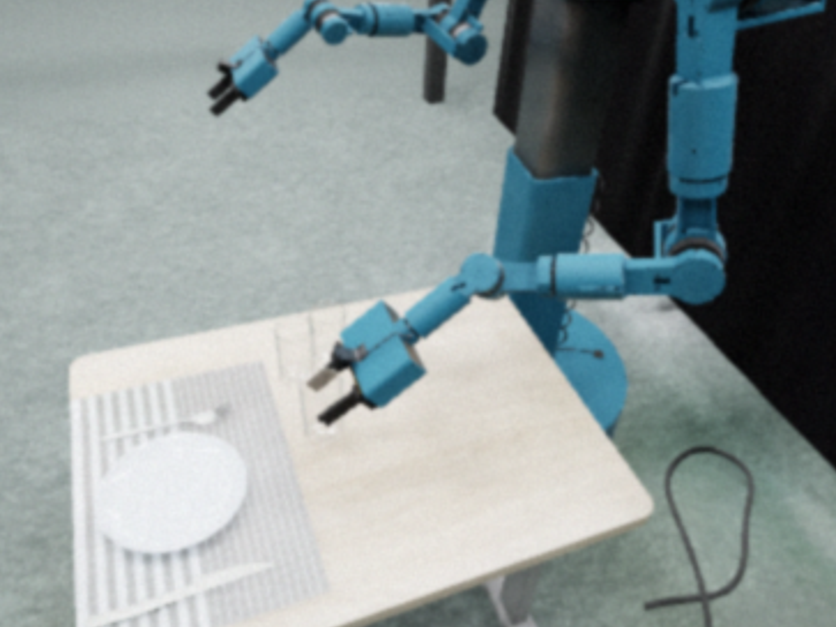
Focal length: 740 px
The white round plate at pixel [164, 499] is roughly 20.0 cm across.
